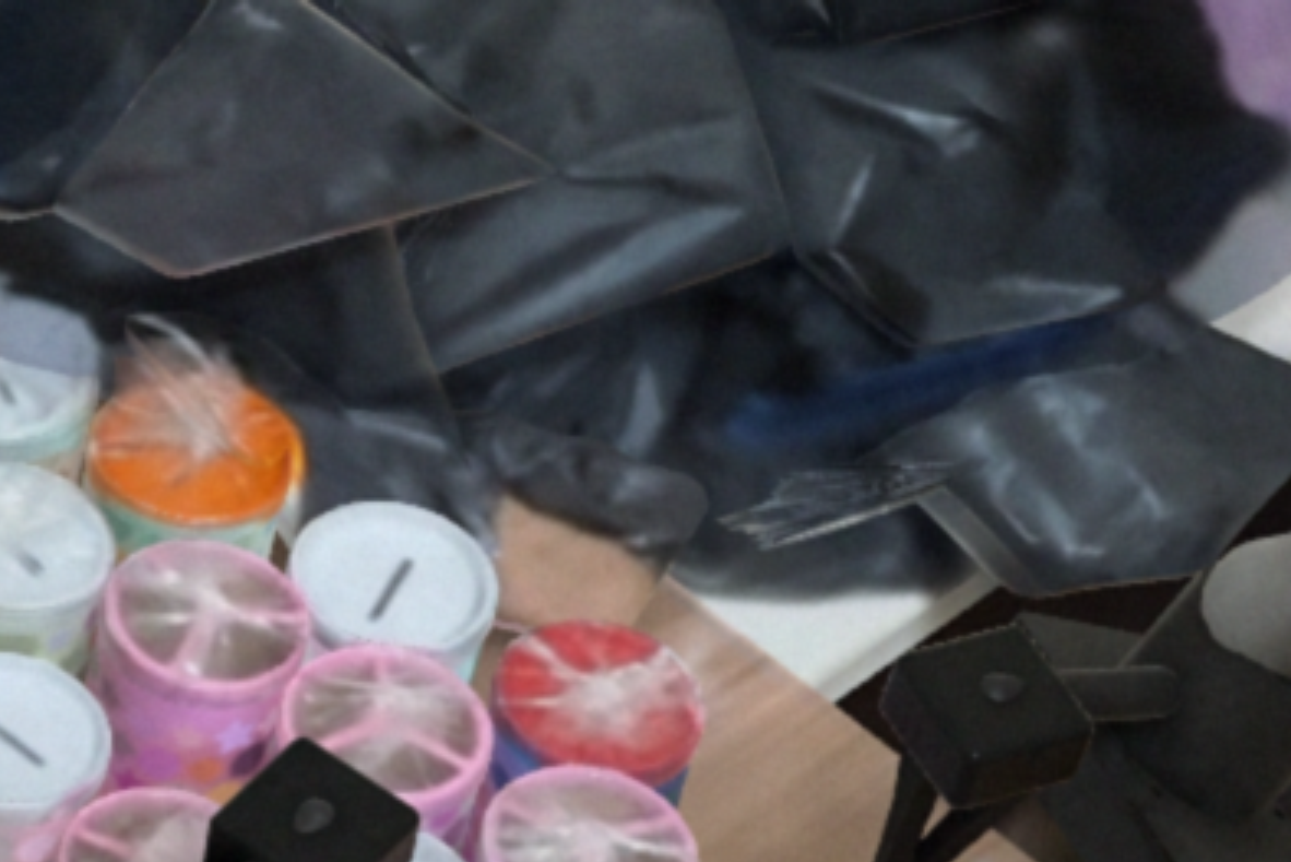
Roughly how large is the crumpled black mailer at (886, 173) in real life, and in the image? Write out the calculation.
Physical size ≈ 11.8 cm
Edges: (770, 78), (1062, 317)
Size in pixels = √((1062 - 770)² + (317 - 78)²) = 377 px
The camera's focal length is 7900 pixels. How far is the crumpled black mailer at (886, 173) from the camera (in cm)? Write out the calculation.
Distance = focal length × physical size / size in pixels = 7900 × 11.8 / 377 = 247.3 cm
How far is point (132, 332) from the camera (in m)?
2.301
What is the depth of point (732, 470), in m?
2.432
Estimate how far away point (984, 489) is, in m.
2.445
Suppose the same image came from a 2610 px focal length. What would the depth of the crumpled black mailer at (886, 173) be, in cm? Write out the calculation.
Distance = focal length × physical size / size in pixels = 2610 × 11.8 / 377 = 81.7 cm
